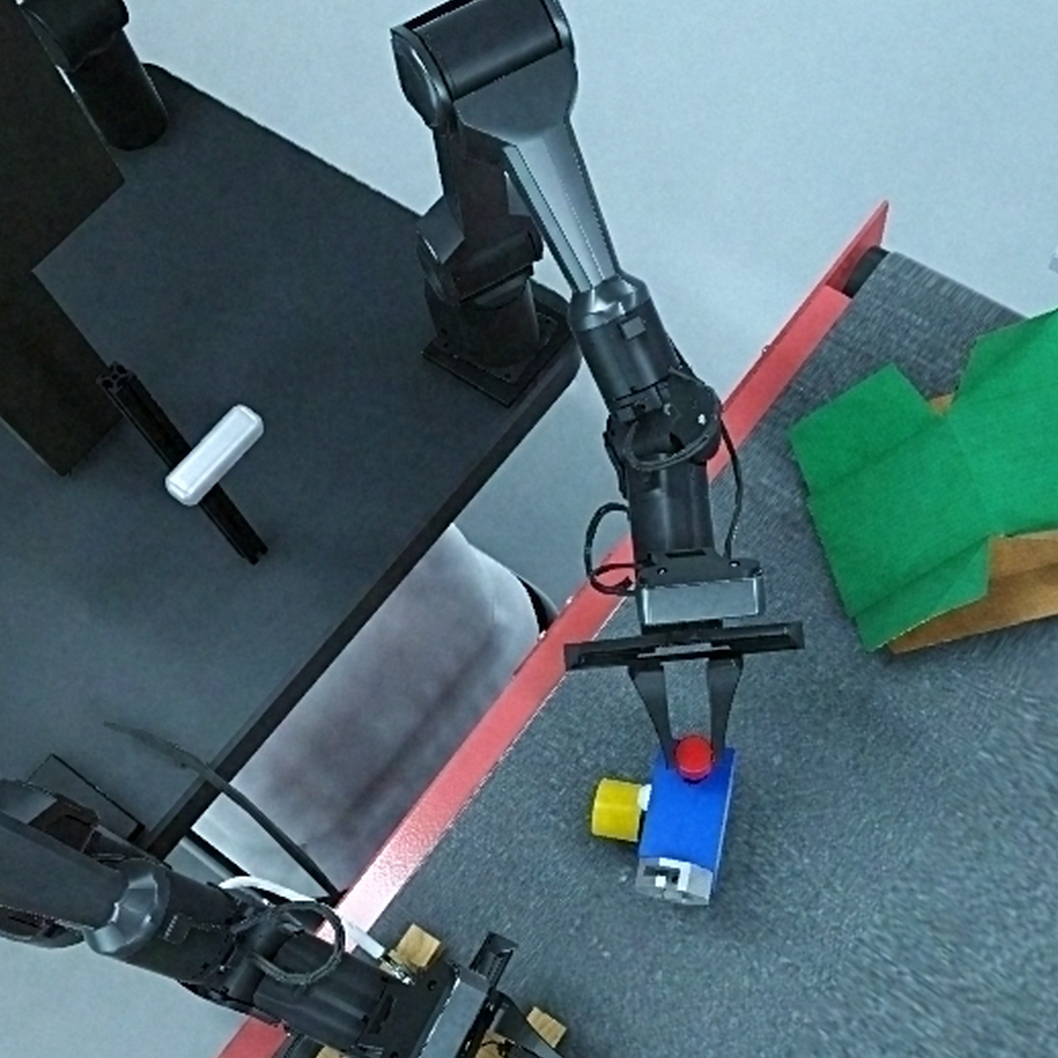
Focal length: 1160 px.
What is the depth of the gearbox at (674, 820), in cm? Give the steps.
True size ≈ 5.6 cm
Endpoints: (645, 815), (724, 829)
Apparent size = √((724 - 645)² + (829 - 815)²) = 80 px
Depth = focal length · true size / apparent size = 1160 · 5.6 / 80 = 81.2 cm
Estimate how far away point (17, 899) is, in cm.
59.4
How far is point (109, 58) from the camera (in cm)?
113.1
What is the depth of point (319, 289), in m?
1.152
